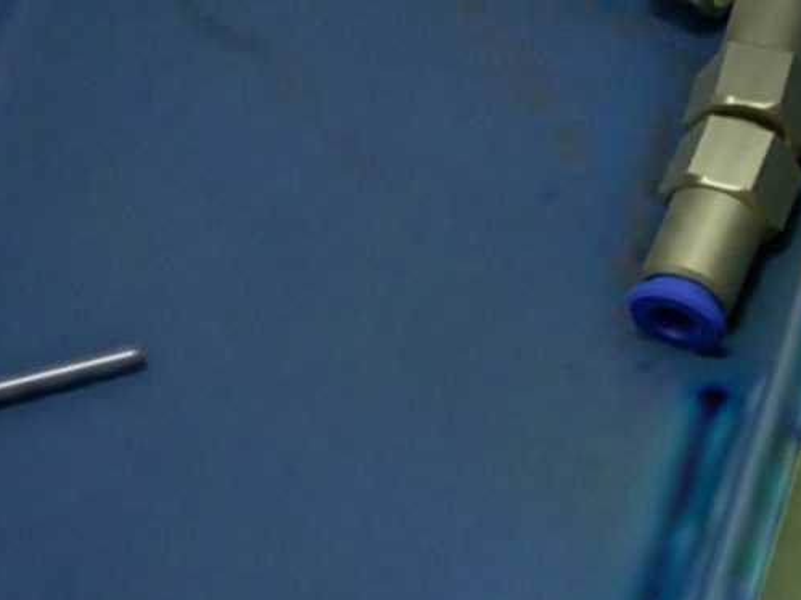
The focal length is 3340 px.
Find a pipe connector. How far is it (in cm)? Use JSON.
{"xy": [726, 203], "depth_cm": 41.3}
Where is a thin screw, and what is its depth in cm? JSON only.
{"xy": [132, 359], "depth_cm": 41.6}
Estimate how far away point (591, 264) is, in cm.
42.5
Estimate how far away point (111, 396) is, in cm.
41.6
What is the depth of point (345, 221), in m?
0.429
